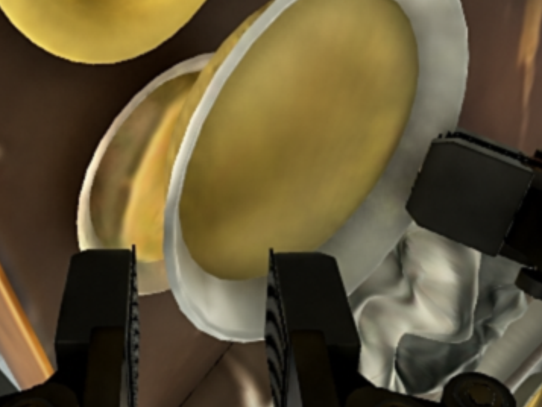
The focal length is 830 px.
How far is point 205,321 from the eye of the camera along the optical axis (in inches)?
5.65

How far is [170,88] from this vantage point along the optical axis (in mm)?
216

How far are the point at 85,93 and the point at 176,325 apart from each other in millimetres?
106

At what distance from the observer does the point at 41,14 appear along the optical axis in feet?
0.551

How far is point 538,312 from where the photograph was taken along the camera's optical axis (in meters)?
0.548

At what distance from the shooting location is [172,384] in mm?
303

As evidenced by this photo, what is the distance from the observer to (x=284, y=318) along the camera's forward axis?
0.103 metres

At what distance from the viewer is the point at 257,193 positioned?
14.4 centimetres

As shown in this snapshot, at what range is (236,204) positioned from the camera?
0.463 feet

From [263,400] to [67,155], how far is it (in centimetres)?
13.6

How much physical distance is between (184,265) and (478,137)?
7.2 centimetres

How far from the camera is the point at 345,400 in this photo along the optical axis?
9.8cm

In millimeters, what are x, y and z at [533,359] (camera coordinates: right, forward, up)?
(150, 518, -89)

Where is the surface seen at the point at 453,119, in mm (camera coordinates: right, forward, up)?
(36, 172, 17)

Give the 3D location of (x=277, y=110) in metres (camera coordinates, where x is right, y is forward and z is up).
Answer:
(0.001, 0.137, 0.015)
